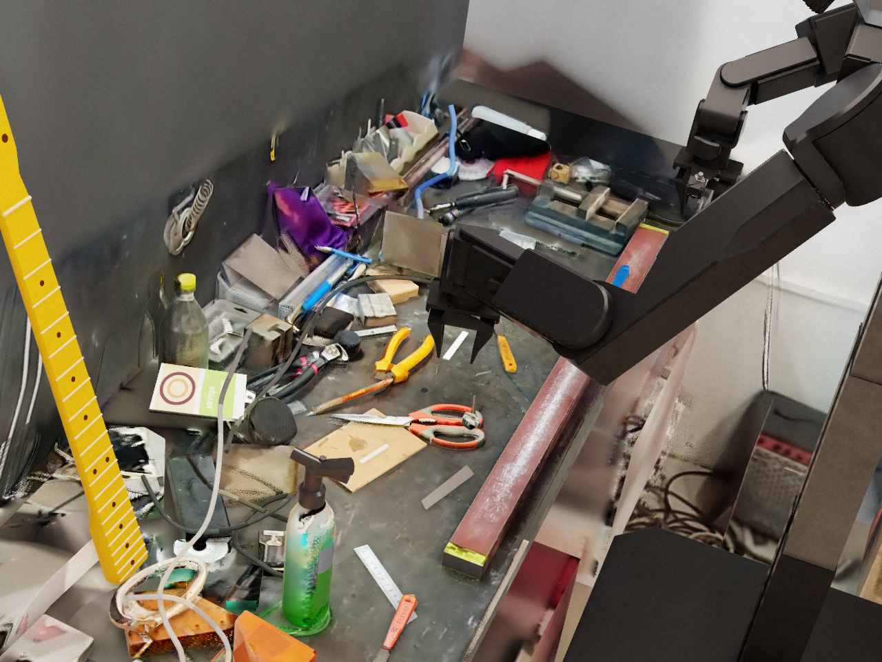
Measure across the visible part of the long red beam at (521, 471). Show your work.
True size: about 5.5 cm
Edges: (498, 458), (535, 479)
Size in the image = sqrt((535 - 498)^2 + (479 - 458)^2) = 43 px
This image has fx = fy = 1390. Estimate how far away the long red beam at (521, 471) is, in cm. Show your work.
Distance from the camera = focal length * true size / size in the image = 1390 * 5.5 / 43 = 177.8 cm
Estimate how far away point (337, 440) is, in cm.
186.7
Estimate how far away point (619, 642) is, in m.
2.295
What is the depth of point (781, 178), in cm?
150.7
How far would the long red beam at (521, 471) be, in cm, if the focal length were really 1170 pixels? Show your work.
Distance from the camera = focal length * true size / size in the image = 1170 * 5.5 / 43 = 149.7 cm
